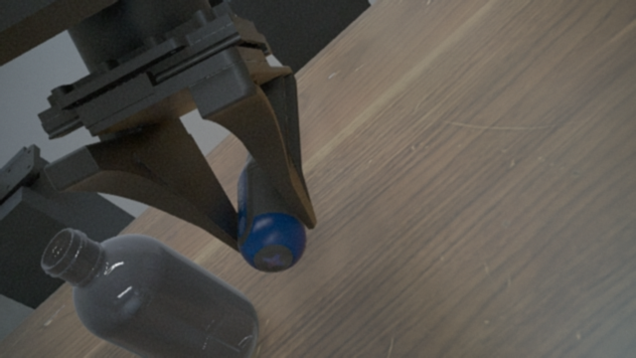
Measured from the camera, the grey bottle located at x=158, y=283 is 32.1 cm away.
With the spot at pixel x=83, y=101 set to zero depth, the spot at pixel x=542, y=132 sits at 13.4 cm.
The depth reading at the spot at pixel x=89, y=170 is 20.9 cm.
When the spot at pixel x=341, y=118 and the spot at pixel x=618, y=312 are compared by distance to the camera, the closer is the spot at pixel x=618, y=312.
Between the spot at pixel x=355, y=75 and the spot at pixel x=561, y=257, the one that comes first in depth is the spot at pixel x=561, y=257.
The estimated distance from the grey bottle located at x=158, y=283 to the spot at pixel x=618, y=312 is 22.8 cm.
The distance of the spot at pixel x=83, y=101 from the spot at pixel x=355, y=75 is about 30.0 cm.
